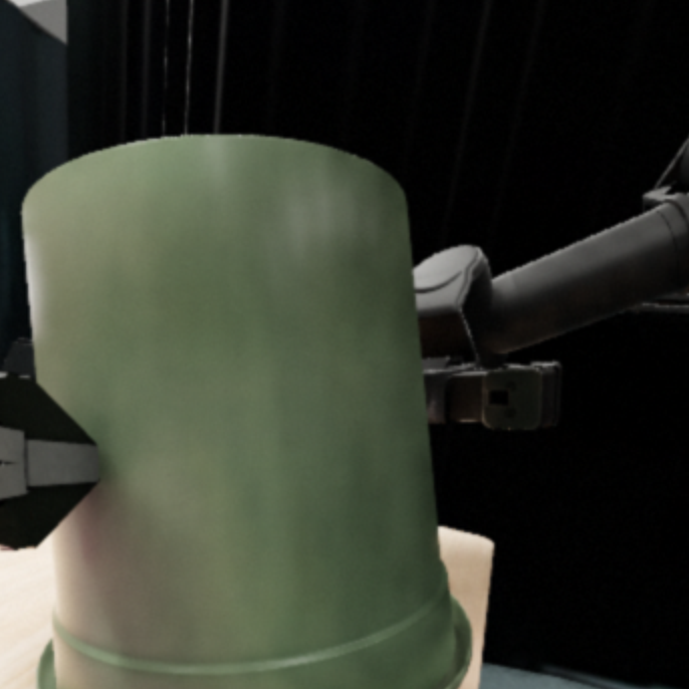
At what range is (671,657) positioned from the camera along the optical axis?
1.151m

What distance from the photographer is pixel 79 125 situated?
5.517 ft

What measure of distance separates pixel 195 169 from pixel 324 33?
1.657 meters

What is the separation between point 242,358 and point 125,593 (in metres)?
0.088

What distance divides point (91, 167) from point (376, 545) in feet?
0.496

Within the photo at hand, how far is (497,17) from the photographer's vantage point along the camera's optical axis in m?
1.443

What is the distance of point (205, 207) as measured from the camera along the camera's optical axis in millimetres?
155

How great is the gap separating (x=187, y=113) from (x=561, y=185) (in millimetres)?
1132

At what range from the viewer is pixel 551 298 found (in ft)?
1.602

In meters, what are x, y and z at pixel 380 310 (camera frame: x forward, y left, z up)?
(0.179, -0.010, 0.005)

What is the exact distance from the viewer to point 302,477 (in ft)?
0.472

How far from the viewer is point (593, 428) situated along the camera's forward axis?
1.245m

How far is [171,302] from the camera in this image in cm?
14.8

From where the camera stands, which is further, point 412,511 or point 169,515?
point 412,511

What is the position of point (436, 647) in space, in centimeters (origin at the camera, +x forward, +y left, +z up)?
(16.3, -3.7, -12.5)
